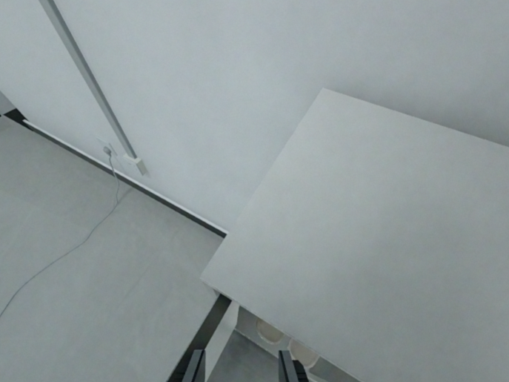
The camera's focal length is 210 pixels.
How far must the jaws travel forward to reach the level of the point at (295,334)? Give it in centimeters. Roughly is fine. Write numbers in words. one centimetre
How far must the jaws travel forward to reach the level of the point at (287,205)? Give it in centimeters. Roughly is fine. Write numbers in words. six centimetres
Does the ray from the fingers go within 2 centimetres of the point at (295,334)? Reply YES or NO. NO
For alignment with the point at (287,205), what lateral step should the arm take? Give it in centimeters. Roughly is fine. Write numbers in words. right: four centimetres
